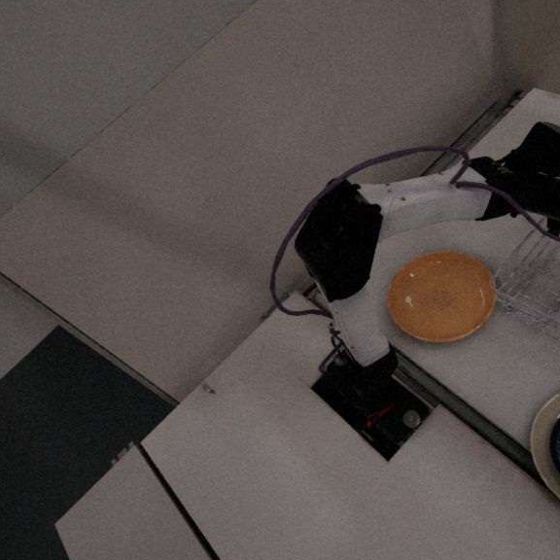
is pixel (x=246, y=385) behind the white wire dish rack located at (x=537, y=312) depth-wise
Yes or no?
yes

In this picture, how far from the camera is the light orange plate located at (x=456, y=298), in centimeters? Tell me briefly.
I'd estimate 100 cm.

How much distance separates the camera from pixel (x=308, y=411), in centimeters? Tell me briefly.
Approximately 99 cm.

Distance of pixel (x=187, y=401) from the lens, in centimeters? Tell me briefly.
It's about 111 cm away.

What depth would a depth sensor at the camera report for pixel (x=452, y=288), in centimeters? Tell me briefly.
Looks like 102 cm.

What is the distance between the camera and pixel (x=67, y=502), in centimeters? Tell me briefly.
Roughly 201 cm from the viewpoint.

